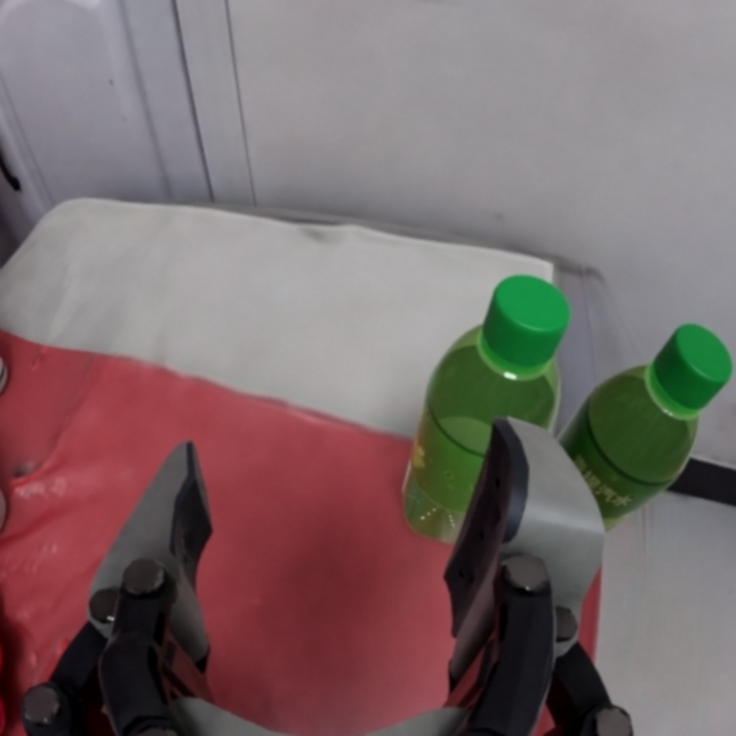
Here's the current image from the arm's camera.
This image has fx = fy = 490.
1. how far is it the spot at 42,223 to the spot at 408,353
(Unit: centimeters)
Roughly 54.2 cm
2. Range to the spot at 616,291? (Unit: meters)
Roughly 0.575 m
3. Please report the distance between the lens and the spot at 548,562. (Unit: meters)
Roughly 0.078 m
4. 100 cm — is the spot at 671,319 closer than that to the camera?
Yes
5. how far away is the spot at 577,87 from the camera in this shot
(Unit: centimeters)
Roughly 39.6 cm
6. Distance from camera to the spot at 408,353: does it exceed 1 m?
No
